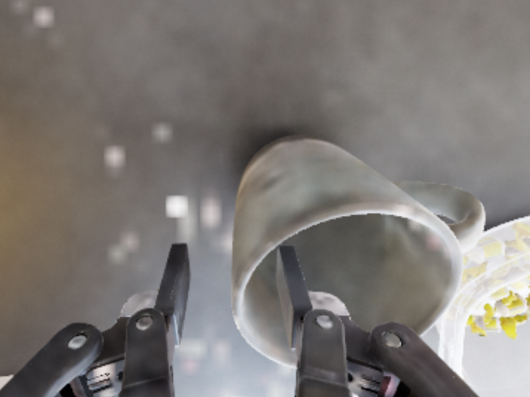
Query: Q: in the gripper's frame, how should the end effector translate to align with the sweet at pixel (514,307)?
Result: right by 24.9 centimetres / down by 11.9 centimetres
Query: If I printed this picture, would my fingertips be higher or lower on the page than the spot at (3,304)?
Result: higher
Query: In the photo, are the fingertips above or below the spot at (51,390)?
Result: above
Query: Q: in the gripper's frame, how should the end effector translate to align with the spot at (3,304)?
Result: left by 19.7 centimetres / down by 11.1 centimetres
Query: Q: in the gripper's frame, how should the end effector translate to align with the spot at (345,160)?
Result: right by 5.0 centimetres / up by 4.2 centimetres
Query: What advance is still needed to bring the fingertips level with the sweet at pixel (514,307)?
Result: 7.6 centimetres
